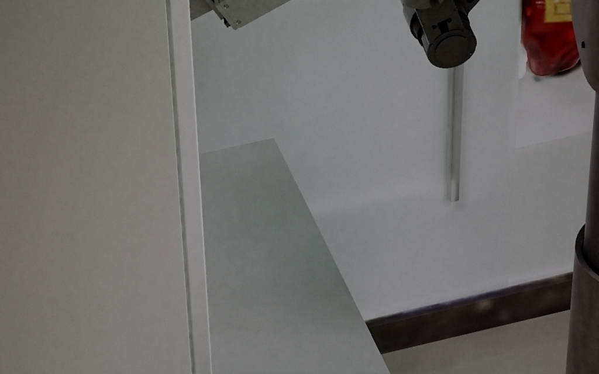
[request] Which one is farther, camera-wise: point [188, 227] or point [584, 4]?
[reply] Point [584, 4].
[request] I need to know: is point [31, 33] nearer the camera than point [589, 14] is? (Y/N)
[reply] Y.
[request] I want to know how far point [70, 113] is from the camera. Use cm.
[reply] 166 centimeters.
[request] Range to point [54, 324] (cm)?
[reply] 178 centimeters.
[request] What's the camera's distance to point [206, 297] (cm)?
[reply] 182 centimeters.
